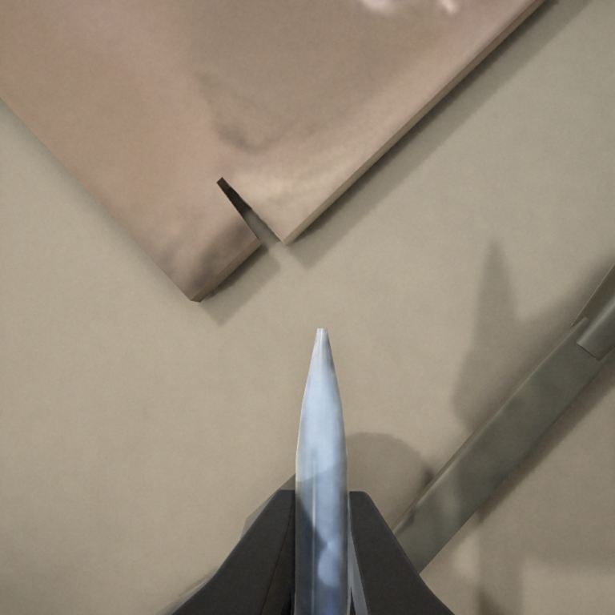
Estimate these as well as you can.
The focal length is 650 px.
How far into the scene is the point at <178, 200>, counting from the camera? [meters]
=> 0.157 m
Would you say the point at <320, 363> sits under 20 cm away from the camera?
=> yes
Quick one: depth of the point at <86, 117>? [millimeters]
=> 159 mm
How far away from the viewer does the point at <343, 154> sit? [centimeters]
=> 15.5 cm
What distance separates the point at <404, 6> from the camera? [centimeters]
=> 15.6 cm
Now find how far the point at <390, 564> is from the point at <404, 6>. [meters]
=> 0.129 m
